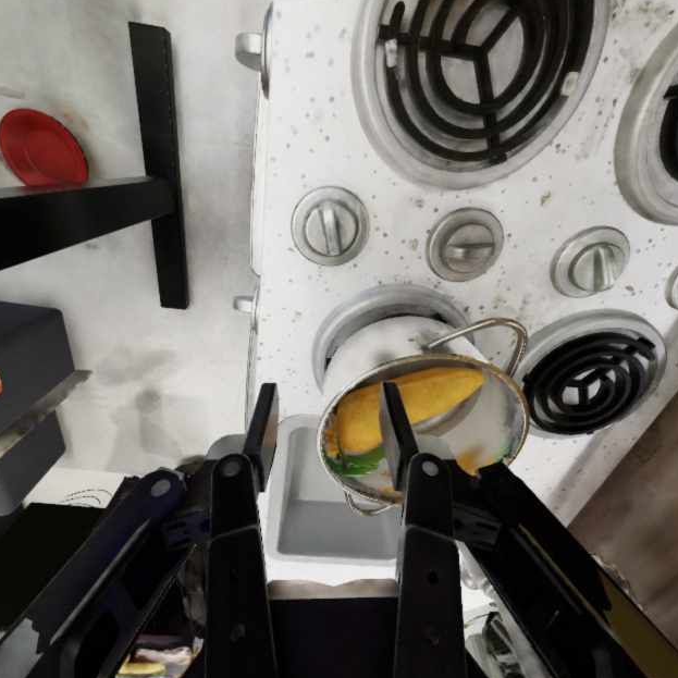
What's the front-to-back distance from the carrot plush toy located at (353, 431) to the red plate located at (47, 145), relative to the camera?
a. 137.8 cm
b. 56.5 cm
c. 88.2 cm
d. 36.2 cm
d
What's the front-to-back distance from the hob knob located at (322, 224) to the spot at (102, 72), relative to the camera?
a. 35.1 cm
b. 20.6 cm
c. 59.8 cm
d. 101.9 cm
a
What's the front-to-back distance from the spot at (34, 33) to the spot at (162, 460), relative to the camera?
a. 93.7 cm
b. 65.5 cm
b
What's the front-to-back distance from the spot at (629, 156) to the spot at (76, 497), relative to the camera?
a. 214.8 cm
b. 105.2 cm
b
